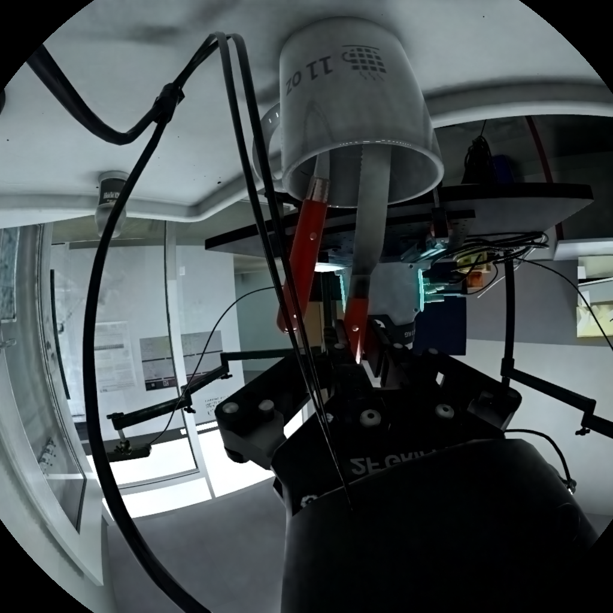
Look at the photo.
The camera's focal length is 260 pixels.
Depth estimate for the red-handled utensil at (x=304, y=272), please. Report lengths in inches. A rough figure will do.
6 inches.
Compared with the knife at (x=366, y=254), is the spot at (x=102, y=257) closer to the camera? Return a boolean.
True
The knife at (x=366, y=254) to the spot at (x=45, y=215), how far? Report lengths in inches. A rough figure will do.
18 inches.
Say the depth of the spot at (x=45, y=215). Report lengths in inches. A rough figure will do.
9 inches.
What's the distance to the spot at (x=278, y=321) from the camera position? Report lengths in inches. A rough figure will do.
6 inches.
